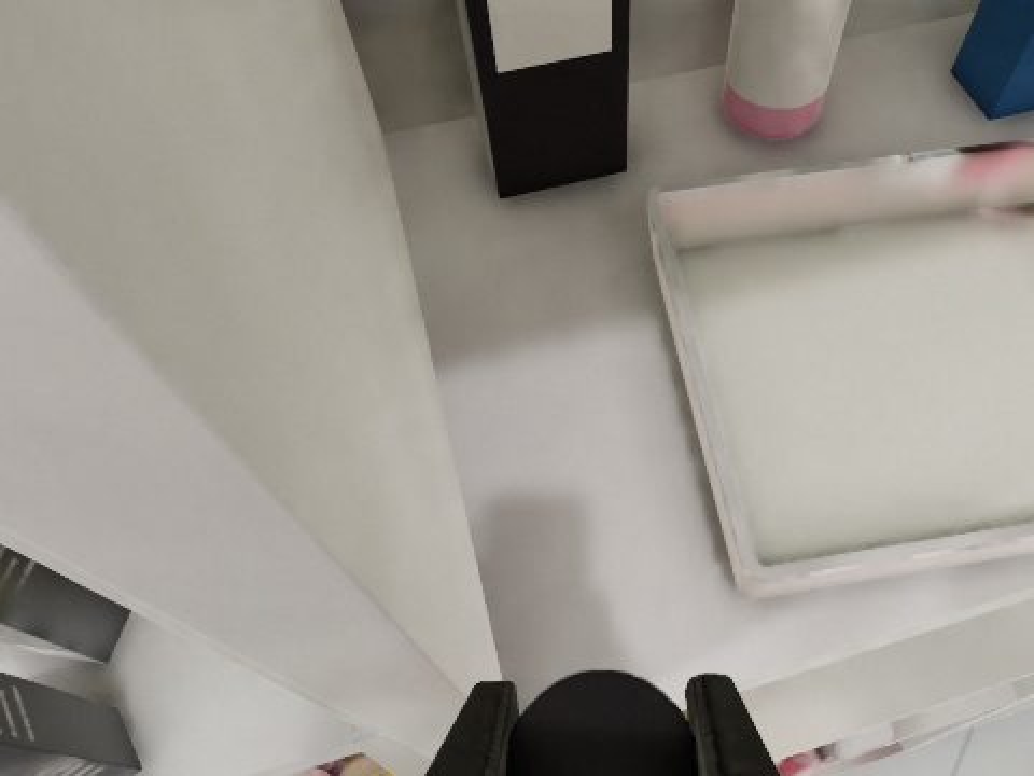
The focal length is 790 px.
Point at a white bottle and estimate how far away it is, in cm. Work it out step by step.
Position in the image: (763, 102)
Edge pixels: (726, 58), (831, 73)
Span in the image = √((831 − 726)² + (73 − 58)²) = 106 px
True span ≈ 4.9 cm
Depth = focal length × true span / span in the image = 790 × 4.9 / 106 = 36.5 cm
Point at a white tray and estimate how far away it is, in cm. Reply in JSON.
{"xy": [1009, 326], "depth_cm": 33.2}
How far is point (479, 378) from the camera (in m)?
0.326
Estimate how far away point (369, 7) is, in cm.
34.5
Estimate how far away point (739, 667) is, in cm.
26.7
